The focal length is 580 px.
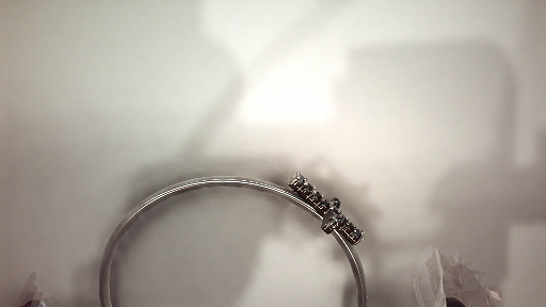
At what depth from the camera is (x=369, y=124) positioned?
110 millimetres

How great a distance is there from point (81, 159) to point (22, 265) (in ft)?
0.087

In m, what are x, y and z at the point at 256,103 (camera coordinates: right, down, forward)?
(-0.003, -0.009, 0.108)

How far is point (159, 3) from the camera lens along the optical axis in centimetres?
10.1

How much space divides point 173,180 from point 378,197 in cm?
4.0

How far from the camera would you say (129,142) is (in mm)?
109

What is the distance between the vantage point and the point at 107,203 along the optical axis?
0.113m

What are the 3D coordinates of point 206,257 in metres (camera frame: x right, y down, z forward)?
(-0.014, 0.021, 0.117)

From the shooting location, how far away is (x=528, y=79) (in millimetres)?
108

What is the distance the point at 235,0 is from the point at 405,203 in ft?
0.168

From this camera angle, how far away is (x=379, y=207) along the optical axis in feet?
0.377

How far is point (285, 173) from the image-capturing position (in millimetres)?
112

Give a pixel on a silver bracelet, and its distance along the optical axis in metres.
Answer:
(325,208), 0.106 metres

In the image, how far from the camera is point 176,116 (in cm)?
10.8
